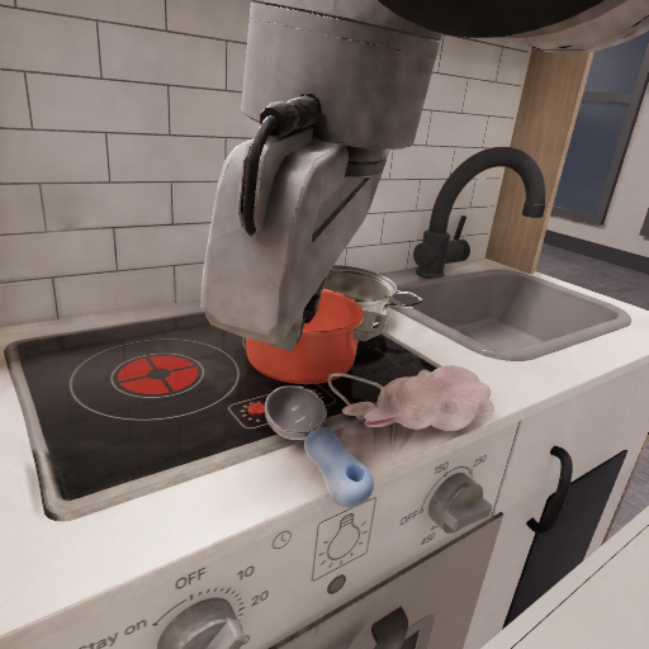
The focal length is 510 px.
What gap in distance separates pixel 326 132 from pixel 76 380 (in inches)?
8.88

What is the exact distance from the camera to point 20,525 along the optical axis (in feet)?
0.731

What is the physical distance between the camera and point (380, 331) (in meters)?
0.339

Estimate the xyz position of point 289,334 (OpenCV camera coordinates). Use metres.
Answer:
(-0.020, 0.005, 0.289)

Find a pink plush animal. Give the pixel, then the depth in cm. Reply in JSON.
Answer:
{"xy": [445, 408], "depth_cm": 30.4}

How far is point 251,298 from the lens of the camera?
0.645 ft

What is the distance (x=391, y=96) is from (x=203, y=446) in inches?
7.80

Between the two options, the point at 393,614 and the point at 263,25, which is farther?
the point at 393,614

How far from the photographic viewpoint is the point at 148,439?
0.278m

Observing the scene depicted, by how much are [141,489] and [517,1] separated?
0.785ft

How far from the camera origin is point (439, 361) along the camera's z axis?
0.403 metres

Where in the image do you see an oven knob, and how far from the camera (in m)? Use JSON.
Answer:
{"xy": [451, 500], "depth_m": 0.325}

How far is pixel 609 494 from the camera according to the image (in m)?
0.560

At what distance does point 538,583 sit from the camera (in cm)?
53.6

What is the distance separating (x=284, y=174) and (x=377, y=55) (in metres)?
0.068

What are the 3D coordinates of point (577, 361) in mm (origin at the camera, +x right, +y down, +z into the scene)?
(213, 31, 426)

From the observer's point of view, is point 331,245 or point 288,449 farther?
point 288,449

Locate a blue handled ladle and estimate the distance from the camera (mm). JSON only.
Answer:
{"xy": [285, 416], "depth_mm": 300}

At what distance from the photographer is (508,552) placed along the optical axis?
18.00 inches

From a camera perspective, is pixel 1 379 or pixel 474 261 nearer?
pixel 1 379
